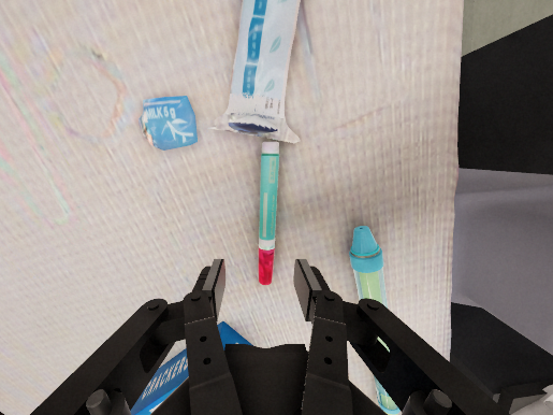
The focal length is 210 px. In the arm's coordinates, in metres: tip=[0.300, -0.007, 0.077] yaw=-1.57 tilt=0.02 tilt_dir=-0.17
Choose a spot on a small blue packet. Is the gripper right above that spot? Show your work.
Small blue packet: pixel (164, 133)
Where the gripper would land: (257, 229)
Offset right in the picture ≈ -0.081 m
Offset up in the picture ≈ 0.093 m
Picture right, in the arm's axes = (cos(yaw), sin(yaw)) = (cos(-1.57), sin(-1.57)) = (0.001, -1.000)
Picture up, in the arm's axes = (-sin(yaw), cos(yaw)) = (1.000, 0.001)
Move = offset right * picture right + offset up * picture up = -0.081 * (0.001, -1.000) + 0.093 * (1.000, 0.001) = (0.093, 0.081) m
Target = tip + move = (0.300, -0.007) + (0.093, 0.081) = (0.393, 0.074) m
Length of the move = sqrt(0.093^2 + 0.081^2) = 0.123 m
Lined up (within 0.02 m)? 0.123 >= 0.02, so no
